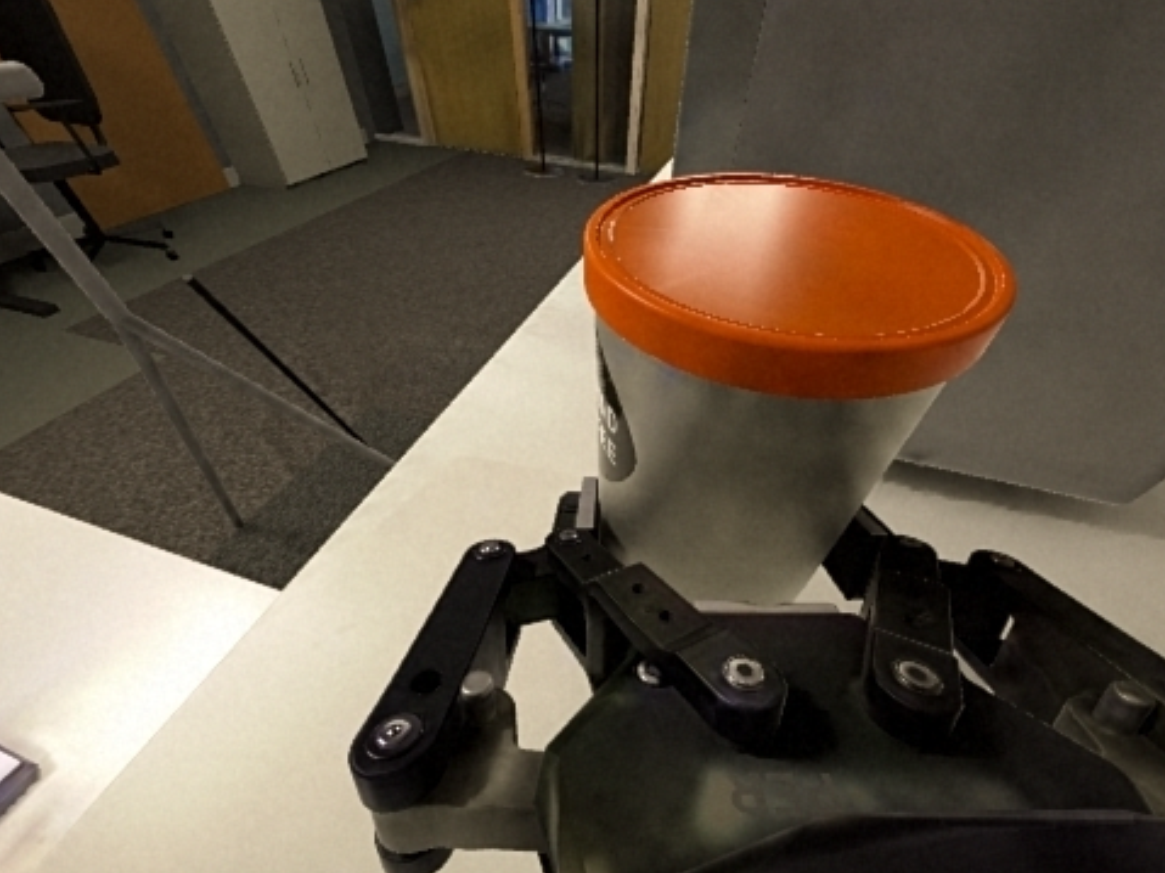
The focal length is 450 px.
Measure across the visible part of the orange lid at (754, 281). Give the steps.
Physical size ~ 6.5 cm
Edge pixels: (583, 260), (1009, 313)
Apparent size = sqrt((1009 - 583)**2 + (313 - 260)**2) = 429 px
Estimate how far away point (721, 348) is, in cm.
6.5
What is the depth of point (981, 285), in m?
0.075
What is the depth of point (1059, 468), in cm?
26.1
